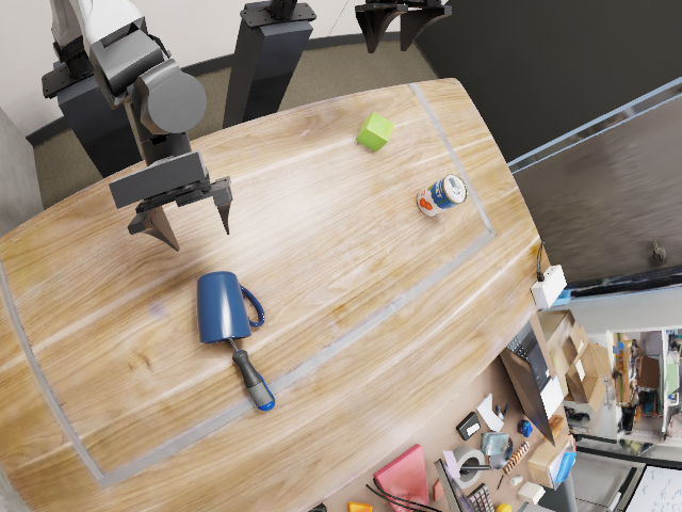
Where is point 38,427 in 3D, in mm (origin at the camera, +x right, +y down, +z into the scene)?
(-535, 303, 350)

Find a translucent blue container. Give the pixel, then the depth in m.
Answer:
(490,447), 0.785 m

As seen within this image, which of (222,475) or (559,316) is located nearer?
(222,475)

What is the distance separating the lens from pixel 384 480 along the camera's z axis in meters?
0.673

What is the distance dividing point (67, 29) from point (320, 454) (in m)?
0.887

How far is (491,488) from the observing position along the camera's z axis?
0.822 metres

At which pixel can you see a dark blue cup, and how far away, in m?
(214,290), 0.463 m

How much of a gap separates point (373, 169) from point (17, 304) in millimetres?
766

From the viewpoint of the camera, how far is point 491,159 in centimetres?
86.9

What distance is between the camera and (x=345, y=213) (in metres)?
0.651

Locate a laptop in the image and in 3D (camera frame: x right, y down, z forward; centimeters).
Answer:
(535,371), at (66.6, 39.6, 94.7)

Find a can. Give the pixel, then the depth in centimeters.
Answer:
[448,194], 63.6 centimeters

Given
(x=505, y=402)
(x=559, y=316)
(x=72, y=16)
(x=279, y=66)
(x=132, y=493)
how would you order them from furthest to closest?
(x=559, y=316) > (x=505, y=402) > (x=279, y=66) > (x=132, y=493) > (x=72, y=16)

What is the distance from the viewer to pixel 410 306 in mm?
672

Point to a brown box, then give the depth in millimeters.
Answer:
[551,458], 838 millimeters

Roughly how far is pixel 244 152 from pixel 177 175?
1.169 feet

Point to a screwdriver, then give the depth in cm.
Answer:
(266, 404), 49.5 cm

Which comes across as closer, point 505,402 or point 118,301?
point 118,301

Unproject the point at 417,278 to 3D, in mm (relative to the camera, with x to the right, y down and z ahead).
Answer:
(162, 49, 689)

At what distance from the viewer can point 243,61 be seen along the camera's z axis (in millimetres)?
813

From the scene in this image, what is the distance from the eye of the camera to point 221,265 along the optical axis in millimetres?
542

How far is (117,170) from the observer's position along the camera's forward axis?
831 millimetres

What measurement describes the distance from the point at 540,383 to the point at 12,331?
1.445 m
